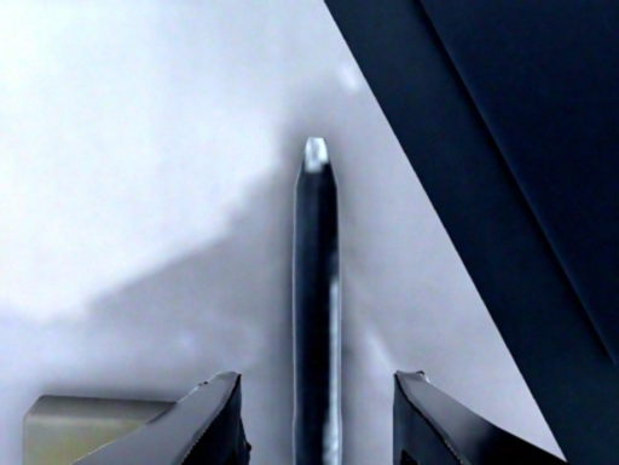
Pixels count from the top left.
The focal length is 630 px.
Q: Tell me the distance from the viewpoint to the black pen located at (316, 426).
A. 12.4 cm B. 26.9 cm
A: A
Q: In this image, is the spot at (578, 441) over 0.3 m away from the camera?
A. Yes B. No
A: B
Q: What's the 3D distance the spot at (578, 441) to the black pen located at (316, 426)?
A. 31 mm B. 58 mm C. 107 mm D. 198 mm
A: B
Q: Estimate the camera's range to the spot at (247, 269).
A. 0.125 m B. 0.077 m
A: A
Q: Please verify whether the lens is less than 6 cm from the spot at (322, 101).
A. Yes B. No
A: B
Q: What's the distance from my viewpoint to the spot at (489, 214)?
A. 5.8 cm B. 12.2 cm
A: B
